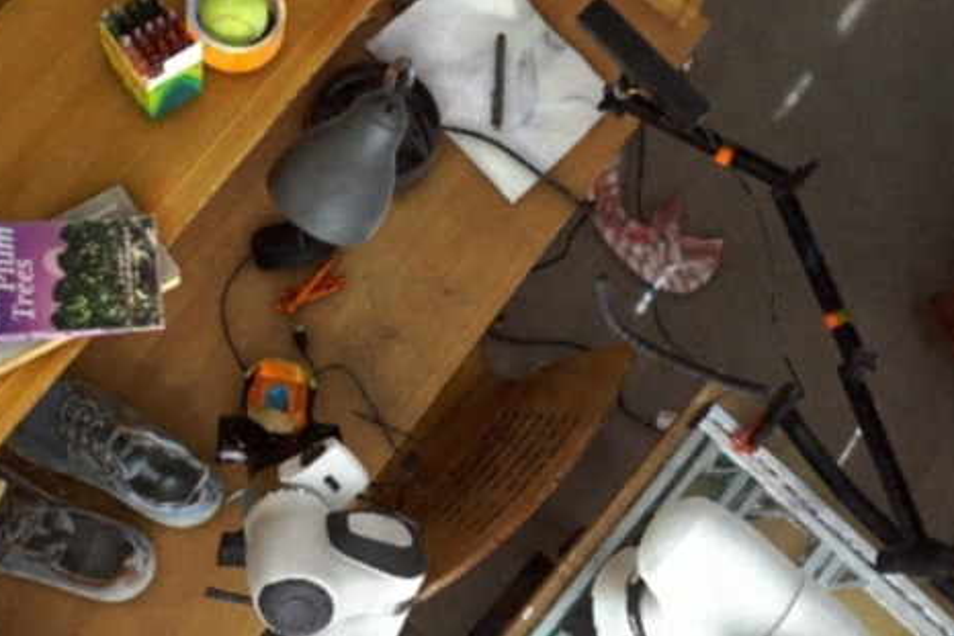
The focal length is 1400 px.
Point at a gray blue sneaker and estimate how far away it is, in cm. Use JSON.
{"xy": [93, 448], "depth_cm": 152.6}
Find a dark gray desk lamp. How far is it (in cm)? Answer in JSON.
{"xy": [324, 172], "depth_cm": 135.1}
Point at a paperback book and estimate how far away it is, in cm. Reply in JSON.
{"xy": [33, 258], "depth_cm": 118.0}
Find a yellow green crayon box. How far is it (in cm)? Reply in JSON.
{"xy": [175, 78], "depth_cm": 122.3}
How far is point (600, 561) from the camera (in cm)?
160.8
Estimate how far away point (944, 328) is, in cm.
265.8
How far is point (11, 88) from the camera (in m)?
1.272
